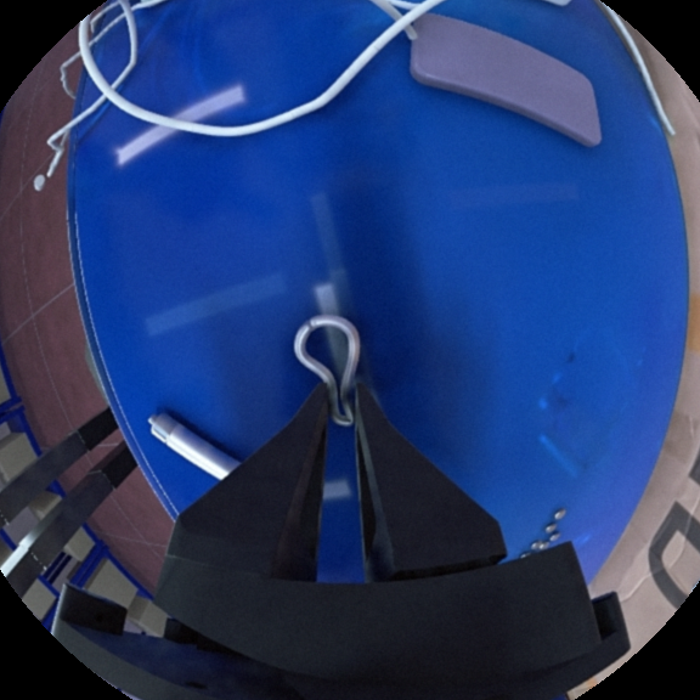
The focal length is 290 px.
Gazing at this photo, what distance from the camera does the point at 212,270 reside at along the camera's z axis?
10.4cm

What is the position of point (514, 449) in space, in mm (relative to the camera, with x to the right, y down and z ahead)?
(84, 52, 127)

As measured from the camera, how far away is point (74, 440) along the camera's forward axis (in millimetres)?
360

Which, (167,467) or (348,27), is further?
(167,467)

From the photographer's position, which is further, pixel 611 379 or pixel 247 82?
pixel 611 379

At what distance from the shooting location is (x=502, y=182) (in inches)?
3.67

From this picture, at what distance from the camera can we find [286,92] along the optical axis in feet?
0.27

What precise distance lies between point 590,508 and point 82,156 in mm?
413

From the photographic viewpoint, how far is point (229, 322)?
110 millimetres

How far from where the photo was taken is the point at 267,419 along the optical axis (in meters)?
0.12

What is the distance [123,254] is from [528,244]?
18.1cm

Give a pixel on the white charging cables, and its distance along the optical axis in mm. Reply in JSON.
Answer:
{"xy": [379, 40], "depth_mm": 58}

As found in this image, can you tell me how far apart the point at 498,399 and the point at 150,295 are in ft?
0.54

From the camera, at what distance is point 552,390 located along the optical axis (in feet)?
0.39

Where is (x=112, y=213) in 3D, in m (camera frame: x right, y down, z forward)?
(-0.115, -0.064, 0.095)

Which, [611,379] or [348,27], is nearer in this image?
[348,27]

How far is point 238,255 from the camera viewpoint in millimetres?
103

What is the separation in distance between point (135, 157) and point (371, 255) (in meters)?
0.12
